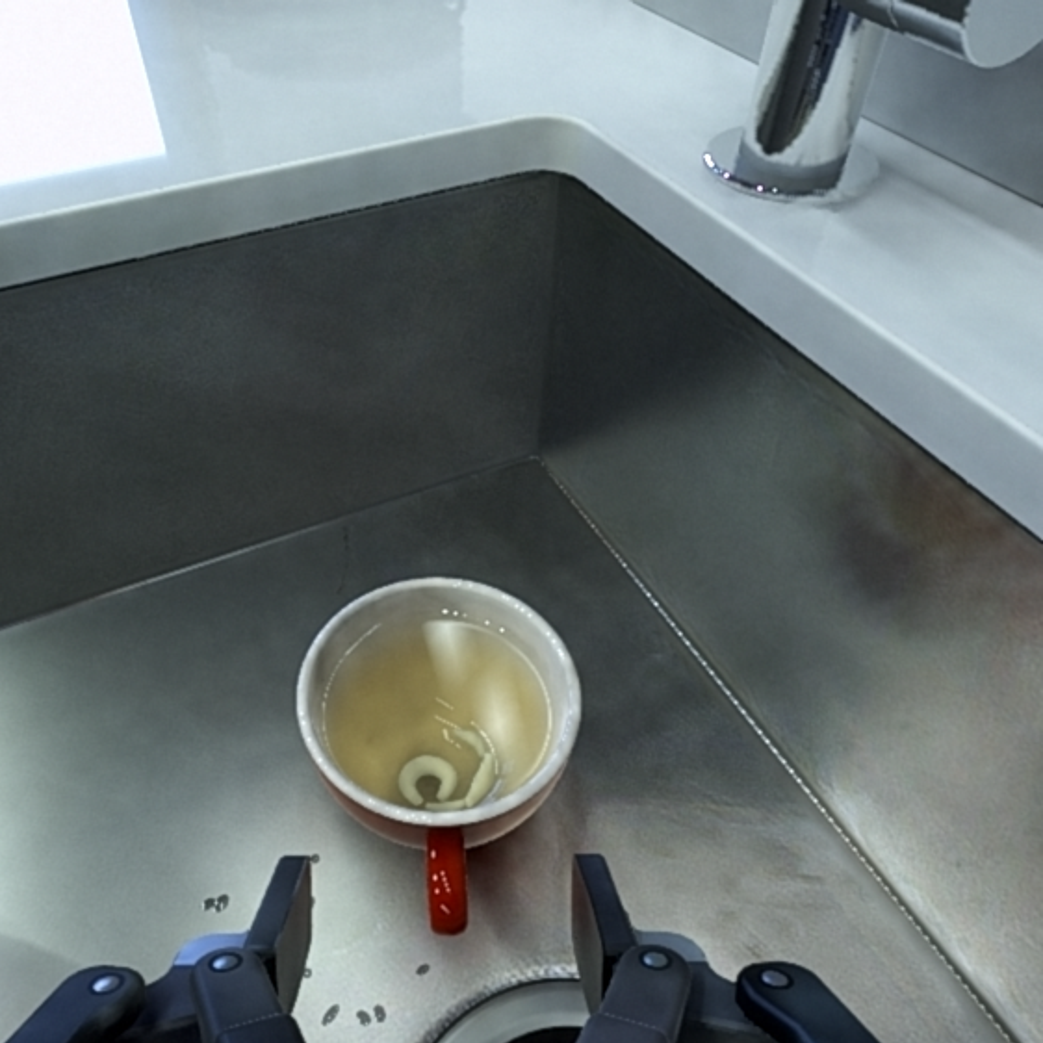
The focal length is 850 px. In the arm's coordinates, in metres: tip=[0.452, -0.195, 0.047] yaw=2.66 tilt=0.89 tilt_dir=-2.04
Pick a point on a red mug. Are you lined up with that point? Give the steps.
Red mug: pixel (463, 683)
Where the gripper would land if lowered straight down: (450, 1011)
Error right in the image ≈ 0.005 m
Error up in the image ≈ 0.090 m
Image right, in the arm's axes = (cos(yaw), sin(yaw)) = (cos(2.66), sin(2.66)) = (-0.886, 0.463)
Image up, in the arm's axes = (-sin(yaw), cos(yaw)) = (-0.463, -0.886)
Move = error right × image right + error up × image up = 0.005 × (-0.886, 0.463) + 0.090 × (-0.463, -0.886) = (-0.046, -0.077) m
Goal = tip + move = (0.452, -0.195) + (-0.046, -0.077) = (0.406, -0.272) m
Length of the move = √((-0.046)² + (-0.077)²) = 0.090 m
Lined up (within 0.02 m)? 0.090 ≥ 0.02, so no
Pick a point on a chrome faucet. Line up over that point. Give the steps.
Chrome faucet: pixel (793, 158)
Where the gripper would land if lowered straight down: (450, 1011)
Error right in the image ≈ 0.108 m
Error up in the image ≈ 0.194 m
Image right, in the arm's axes = (cos(yaw), sin(yaw)) = (cos(2.66), sin(2.66)) = (-0.886, 0.463)
Image up, in the arm's axes = (-sin(yaw), cos(yaw)) = (-0.463, -0.886)
Move = error right × image right + error up × image up = 0.108 × (-0.886, 0.463) + 0.194 × (-0.463, -0.886) = (-0.186, -0.122) m
Goal = tip + move = (0.452, -0.195) + (-0.186, -0.122) = (0.266, -0.317) m
Length of the move = √((-0.186)² + (-0.122)²) = 0.222 m
Already lined up (within 0.02 m)? 0.222 ≥ 0.02, so no
